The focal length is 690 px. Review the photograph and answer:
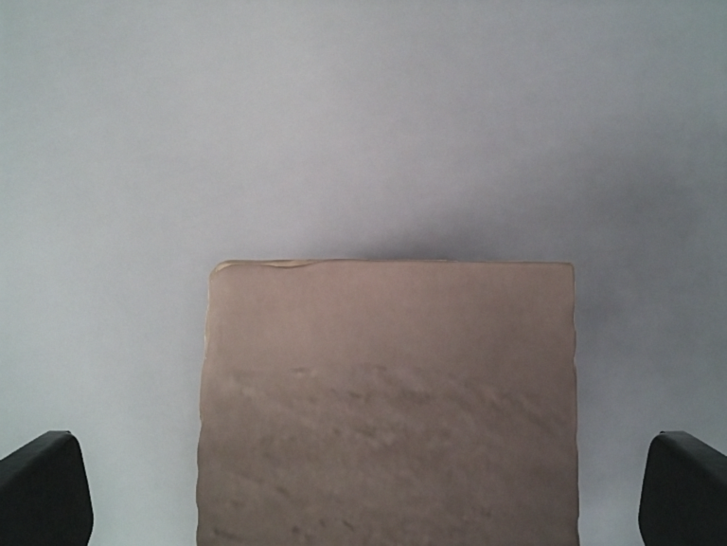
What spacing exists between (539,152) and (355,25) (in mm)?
57

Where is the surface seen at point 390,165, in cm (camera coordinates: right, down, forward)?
(0.7, -2.7, 17.2)

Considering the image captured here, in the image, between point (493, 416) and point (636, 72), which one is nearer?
point (493, 416)

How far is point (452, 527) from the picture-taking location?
0.344ft

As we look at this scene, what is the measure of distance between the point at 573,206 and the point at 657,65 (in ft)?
0.139

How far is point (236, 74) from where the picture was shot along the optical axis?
0.574 ft

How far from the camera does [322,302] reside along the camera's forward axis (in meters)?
0.109

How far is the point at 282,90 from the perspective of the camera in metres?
0.174

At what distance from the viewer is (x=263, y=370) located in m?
0.107

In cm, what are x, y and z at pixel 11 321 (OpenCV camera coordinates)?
(-8.6, 1.2, 16.9)

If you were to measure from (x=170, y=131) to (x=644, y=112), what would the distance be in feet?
0.390

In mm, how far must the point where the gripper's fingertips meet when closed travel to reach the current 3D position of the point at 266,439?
26

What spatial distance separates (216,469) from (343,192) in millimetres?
84

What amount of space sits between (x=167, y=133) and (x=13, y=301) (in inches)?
2.19

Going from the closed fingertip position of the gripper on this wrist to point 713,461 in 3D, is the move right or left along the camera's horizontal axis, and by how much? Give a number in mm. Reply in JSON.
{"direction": "right", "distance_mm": 54}

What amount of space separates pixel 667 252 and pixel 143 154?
13.2cm

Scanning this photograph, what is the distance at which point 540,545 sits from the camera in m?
0.105

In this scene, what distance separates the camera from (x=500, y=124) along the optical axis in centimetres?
17.3

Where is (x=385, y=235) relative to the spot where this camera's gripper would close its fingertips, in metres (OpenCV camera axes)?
(0.005, -0.046, 0.047)

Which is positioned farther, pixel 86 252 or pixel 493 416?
pixel 86 252

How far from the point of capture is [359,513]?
0.105 m

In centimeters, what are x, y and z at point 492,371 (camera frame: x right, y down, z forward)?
(2.0, 1.5, 10.7)

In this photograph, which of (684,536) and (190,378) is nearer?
(684,536)

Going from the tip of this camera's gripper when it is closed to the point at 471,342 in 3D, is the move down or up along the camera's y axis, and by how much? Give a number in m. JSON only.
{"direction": "up", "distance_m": 0.026}

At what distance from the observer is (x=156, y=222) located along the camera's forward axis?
6.73 inches
